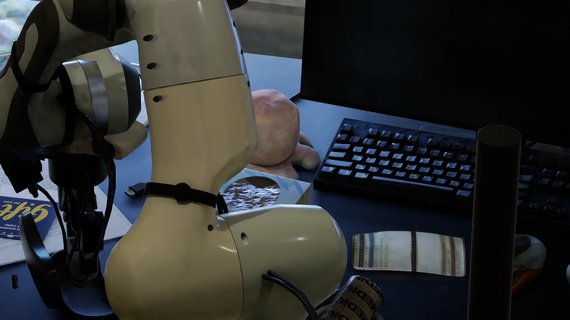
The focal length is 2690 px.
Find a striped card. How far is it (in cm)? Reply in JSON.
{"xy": [391, 257], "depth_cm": 353.0}
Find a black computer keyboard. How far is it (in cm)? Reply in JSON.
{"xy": [388, 151], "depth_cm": 371.6}
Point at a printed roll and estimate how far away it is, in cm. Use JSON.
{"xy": [363, 298], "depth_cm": 334.8}
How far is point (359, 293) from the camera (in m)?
3.350
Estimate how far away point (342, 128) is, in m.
3.755
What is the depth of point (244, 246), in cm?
273.6
